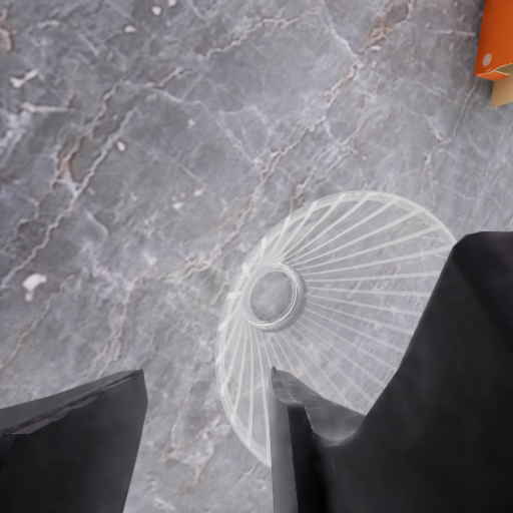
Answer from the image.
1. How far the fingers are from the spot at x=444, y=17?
Roughly 8.7 inches.
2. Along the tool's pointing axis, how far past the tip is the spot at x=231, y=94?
Roughly 5.3 inches.
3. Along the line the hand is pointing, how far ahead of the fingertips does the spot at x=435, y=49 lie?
Roughly 7.1 inches.
